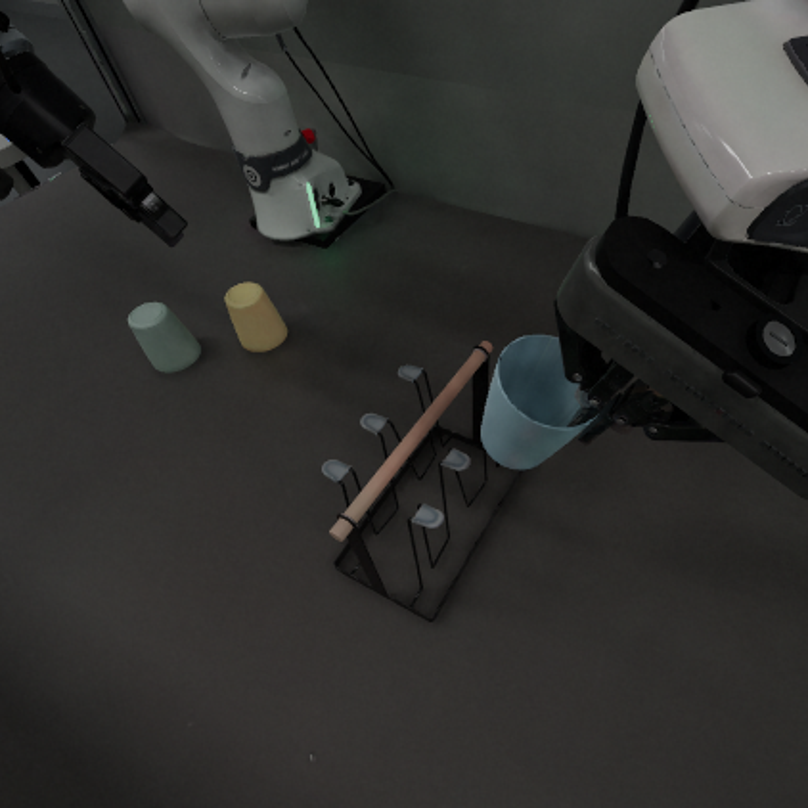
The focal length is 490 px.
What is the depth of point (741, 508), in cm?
58.5
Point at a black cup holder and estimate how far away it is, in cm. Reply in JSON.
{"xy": [385, 475], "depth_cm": 42.1}
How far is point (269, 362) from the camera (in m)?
0.76
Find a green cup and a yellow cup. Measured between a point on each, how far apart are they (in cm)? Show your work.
Green cup: at (171, 339), depth ≈ 72.0 cm
Yellow cup: at (261, 322), depth ≈ 73.5 cm
Gap across the image ≈ 13.0 cm
Depth gap = 73.5 - 72.0 = 1.5 cm
Total distance = √(gap across the image² + depth gap²) = √(13.0² + 1.5²) = 13.1 cm
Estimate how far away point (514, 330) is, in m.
0.77
